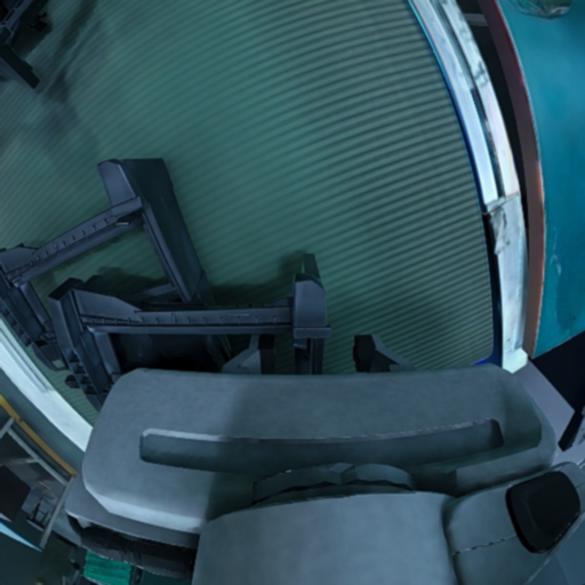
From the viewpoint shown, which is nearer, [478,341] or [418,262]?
[418,262]

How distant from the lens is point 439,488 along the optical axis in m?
0.07

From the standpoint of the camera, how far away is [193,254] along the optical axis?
20.6cm

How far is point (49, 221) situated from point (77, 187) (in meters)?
0.04

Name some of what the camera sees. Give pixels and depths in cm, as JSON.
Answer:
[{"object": "dark housing", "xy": [86, 341], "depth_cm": 16.3}]

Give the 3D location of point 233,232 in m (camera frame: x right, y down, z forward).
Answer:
(-0.042, -0.043, 0.209)

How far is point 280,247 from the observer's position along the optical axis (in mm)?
214

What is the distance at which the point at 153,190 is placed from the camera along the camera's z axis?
0.519 ft

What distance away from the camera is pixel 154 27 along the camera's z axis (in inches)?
5.40

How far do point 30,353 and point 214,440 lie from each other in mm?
329

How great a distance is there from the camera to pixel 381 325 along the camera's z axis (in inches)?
9.65

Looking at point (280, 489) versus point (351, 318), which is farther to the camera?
point (351, 318)

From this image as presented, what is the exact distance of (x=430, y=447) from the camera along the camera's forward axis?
9.5 cm

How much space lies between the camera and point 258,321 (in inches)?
6.37

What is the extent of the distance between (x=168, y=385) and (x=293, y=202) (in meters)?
0.14

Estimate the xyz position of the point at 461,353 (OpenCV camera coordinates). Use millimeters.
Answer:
(166, 60, 262)

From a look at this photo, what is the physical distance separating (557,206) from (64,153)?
1.300 feet

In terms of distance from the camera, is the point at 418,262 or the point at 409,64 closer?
the point at 409,64
